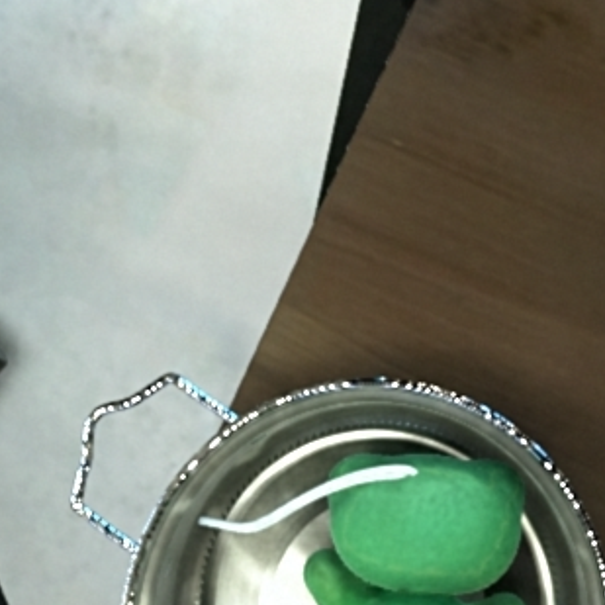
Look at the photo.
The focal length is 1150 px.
- Give me the range from the camera to the spot at column 149, row 449.
A) 58 centimeters B) 100 centimeters C) 174 centimeters
- B)
- Looking at this photo, what's the depth of the spot at column 94, row 294?
A) 49 centimeters B) 102 centimeters C) 24 centimeters
- B)
- distance from the green plush toy at pixel column 392, row 541 to the spot at column 8, row 16?
A) 162 centimeters B) 92 centimeters C) 52 centimeters
- B)
